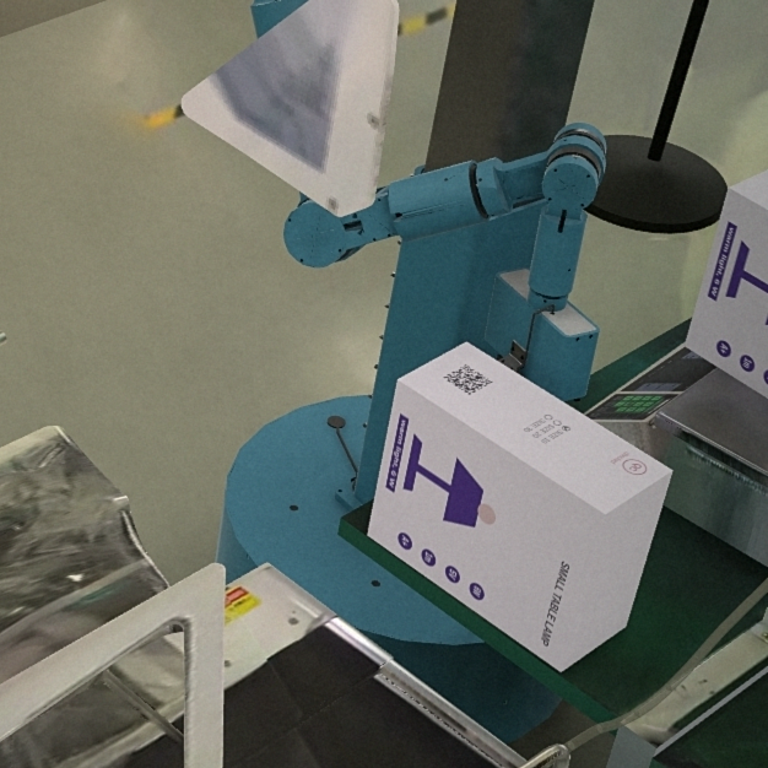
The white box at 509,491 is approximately 0.30 m in width.
